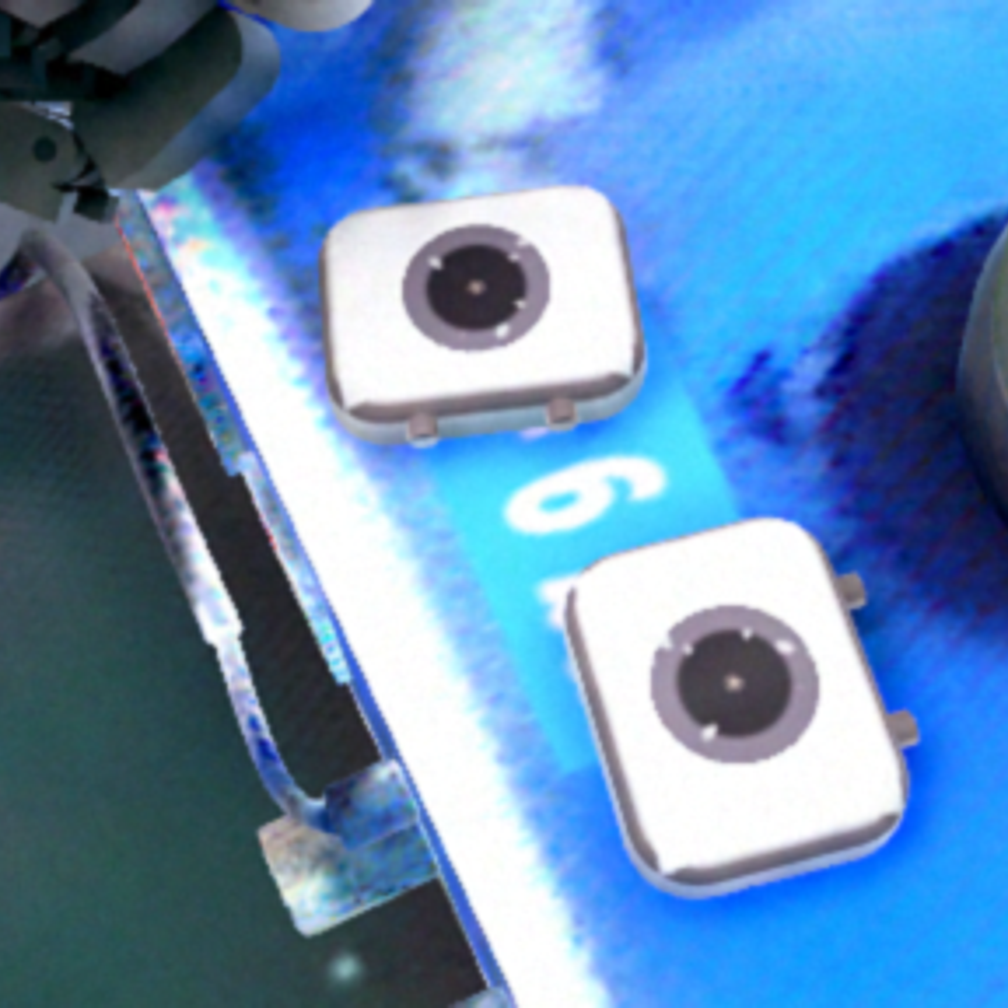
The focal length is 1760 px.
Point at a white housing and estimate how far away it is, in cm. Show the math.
Pixel: (701, 792)
Edge pixels: (695, 532), (796, 874)
Apparent size = sqrt((796 - 695)**2 + (874 - 532)**2) = 357 px
True size ~ 5.1 cm
Distance = focal length * true size / apparent size = 1760 * 5.1 / 357 = 25.1 cm
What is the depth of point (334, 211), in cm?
30.5
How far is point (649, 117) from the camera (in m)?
0.31
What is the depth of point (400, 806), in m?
0.29
